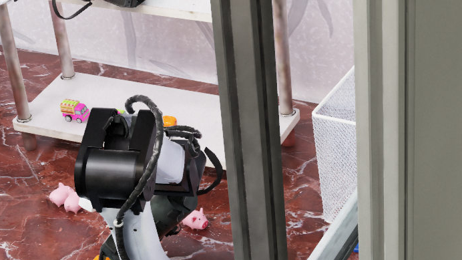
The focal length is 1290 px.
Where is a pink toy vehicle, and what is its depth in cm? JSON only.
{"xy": [67, 106], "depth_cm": 234.2}
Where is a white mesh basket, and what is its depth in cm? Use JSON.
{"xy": [345, 121], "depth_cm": 171.3}
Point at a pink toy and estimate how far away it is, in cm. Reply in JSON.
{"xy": [59, 196], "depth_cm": 224.9}
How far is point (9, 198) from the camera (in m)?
2.297
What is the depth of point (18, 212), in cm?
225.8
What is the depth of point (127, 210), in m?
1.635
